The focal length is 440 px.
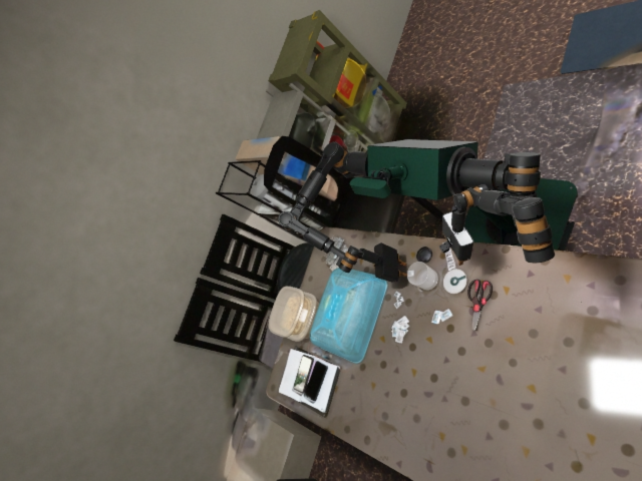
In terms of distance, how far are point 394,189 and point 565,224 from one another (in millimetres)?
971

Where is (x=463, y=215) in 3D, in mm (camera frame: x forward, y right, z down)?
(1354, 440, -76)

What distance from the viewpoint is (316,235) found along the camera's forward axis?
5.644 feet

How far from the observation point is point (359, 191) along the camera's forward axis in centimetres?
150.4

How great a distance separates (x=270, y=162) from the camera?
2.30 m

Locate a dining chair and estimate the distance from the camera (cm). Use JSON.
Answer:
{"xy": [228, 231], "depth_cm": 265.4}

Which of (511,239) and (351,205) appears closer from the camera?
(511,239)

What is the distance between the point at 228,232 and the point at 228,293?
36.5cm

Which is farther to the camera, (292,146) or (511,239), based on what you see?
(292,146)

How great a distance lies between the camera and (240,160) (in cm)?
256.5

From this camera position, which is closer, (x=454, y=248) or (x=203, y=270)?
(x=454, y=248)

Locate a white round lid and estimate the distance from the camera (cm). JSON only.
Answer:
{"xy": [454, 282], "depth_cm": 173.1}

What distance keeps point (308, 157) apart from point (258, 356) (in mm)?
1303

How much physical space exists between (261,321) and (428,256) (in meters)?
1.35

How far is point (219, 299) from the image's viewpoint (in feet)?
8.66

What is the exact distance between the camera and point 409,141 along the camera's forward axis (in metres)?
1.71

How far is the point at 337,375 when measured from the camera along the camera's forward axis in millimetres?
1962

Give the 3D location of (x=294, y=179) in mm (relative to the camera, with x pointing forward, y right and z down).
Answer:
(2574, -155, -355)

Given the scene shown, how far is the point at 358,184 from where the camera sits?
1487 mm
